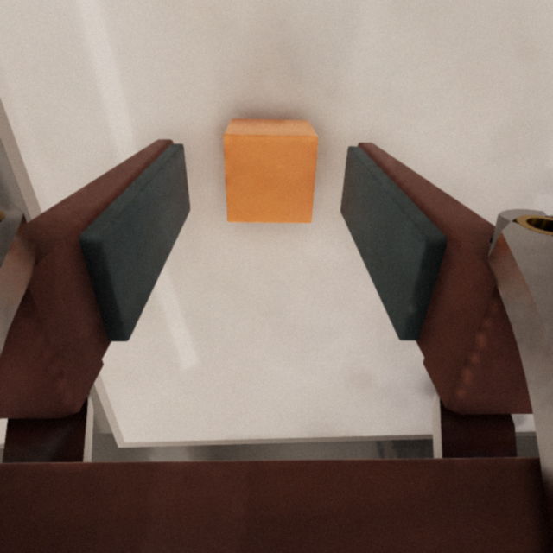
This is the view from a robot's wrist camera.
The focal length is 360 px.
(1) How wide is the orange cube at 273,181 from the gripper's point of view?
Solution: 2.7 cm
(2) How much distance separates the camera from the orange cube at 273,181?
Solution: 11.2 cm
